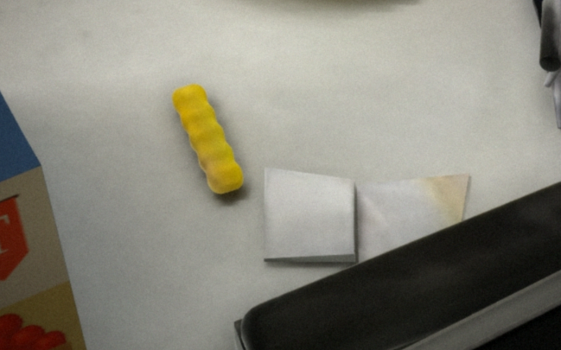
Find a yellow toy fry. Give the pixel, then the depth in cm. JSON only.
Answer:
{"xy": [203, 143], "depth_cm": 78.1}

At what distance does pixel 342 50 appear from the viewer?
0.82m

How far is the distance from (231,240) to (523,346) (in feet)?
0.56

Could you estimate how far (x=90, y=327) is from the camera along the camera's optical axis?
739mm

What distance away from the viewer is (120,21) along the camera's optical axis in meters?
0.84

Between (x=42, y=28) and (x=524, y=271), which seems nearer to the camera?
(x=524, y=271)

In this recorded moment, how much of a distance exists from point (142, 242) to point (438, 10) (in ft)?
0.52

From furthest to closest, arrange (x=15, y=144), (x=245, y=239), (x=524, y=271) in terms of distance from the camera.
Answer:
(x=245, y=239)
(x=524, y=271)
(x=15, y=144)

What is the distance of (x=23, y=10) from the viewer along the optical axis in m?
0.84

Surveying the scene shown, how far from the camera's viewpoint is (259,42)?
2.702 ft

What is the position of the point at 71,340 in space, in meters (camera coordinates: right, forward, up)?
(-0.063, 0.629, -0.050)

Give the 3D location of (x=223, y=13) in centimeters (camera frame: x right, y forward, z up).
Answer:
(-2.3, 83.5, 6.4)

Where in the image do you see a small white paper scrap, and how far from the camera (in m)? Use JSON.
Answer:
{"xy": [310, 221], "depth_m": 0.759}

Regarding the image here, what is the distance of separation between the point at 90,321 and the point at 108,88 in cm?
11.1

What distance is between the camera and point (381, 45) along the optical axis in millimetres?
818

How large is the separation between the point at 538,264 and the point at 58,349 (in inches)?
6.38

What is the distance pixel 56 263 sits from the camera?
603 mm

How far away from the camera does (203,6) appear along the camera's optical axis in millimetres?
838

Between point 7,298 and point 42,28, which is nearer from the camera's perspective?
point 7,298
